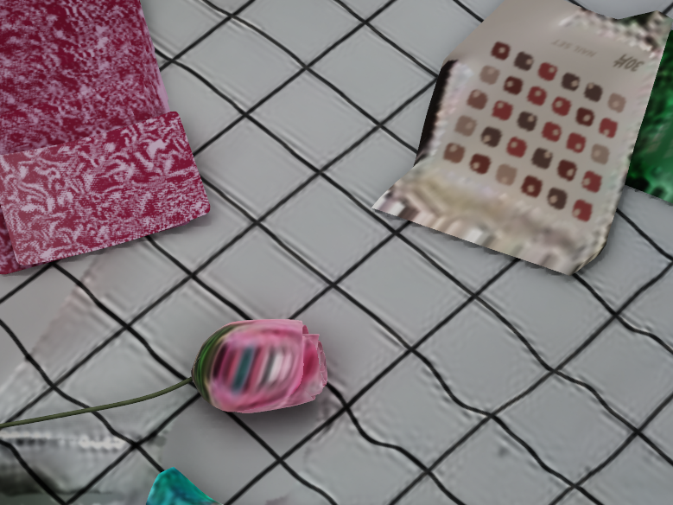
how far the pink rose flower @ (289,368) from the flat rectangular packet @ (516,122)
Answer: 7.1 in
closer to camera: the pink rose flower @ (289,368) or the spot at pixel (117,9)?
Answer: the pink rose flower @ (289,368)
Can you tell how far the flat rectangular packet @ (516,122) is from the camera?
Answer: 43.3 in
Can you estimate how far the spot at pixel (466,10) is from the spot at pixel (461,8)?
Answer: 0.1 in
